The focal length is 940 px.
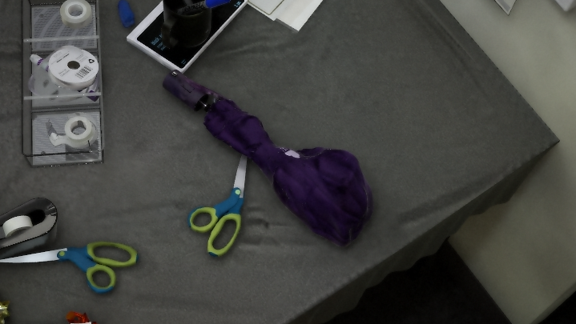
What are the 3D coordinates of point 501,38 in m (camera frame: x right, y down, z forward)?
(0.375, -0.218, 1.646)

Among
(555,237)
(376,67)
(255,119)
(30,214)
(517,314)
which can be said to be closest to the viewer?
(30,214)

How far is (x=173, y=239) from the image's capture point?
58.96 inches

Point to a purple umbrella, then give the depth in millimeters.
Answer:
(320, 177), 1485 millimeters

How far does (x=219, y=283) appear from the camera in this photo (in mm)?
1472

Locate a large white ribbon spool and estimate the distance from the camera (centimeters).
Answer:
[61, 73], 157.1 centimeters

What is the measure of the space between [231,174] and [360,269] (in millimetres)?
265

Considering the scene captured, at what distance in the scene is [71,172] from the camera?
153.6 cm

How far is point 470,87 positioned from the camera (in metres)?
1.68

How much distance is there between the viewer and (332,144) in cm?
160.1

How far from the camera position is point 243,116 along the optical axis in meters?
1.54

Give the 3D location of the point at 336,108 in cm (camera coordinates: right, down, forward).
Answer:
(8.5, -9.3, 163.4)

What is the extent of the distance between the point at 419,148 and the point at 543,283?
520mm

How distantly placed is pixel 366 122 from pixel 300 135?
0.389ft

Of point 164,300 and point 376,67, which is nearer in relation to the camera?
point 164,300

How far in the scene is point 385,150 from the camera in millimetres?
1604

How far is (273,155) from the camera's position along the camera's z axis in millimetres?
1522

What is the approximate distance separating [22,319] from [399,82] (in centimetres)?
74.7

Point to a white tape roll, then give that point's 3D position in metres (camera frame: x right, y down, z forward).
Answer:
[56,138], at (-0.380, -0.038, 1.555)

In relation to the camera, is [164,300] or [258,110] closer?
[164,300]
